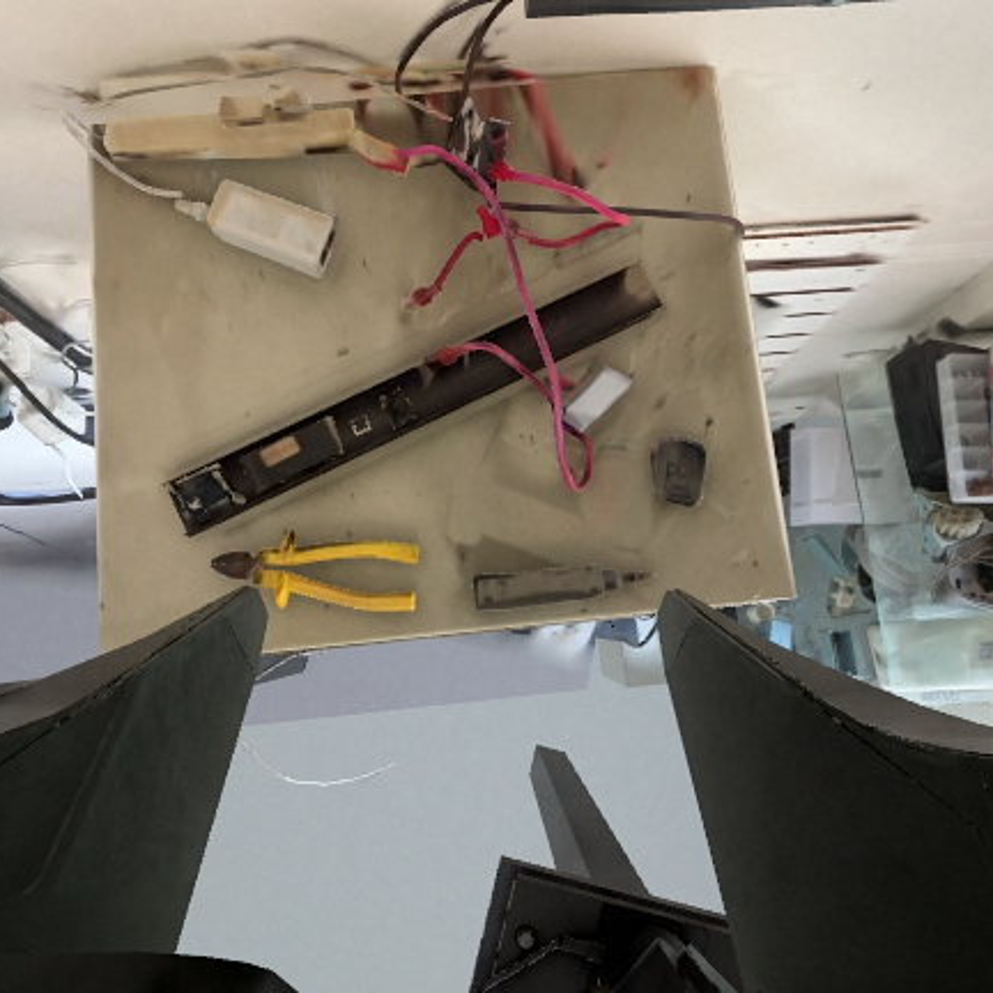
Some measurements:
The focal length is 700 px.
Q: how far are the fingertips from the surface at (x=527, y=591) (centimetres)? Round it. Answer in a sentence. The distance separating the surface at (x=527, y=591) from the fingertips is 39 cm.
Compute the lateral displacement of the yellow handled cutting pliers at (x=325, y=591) from the center of the fingertips. In centimetres, please. Round it. Answer in a sentence. Relative to the jaws, the side-to-side position of the yellow handled cutting pliers is 12 cm to the left.
How far must the fingertips go to be at the dark grey plastic cover at (x=672, y=470) (centimetres)? Round it. Answer in a sentence. Distance from the claw tips to the dark grey plastic cover at (x=672, y=470) is estimated at 45 cm.
